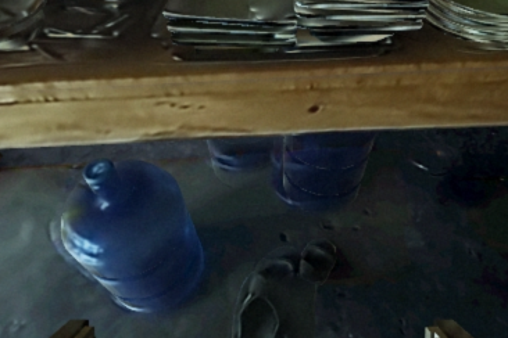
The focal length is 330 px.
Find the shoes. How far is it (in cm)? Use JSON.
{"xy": [269, 273], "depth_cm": 86.1}
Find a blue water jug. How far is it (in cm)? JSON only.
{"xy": [135, 259], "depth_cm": 63.4}
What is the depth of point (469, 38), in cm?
29.5
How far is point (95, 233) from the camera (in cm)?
61.1
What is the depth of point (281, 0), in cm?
31.3
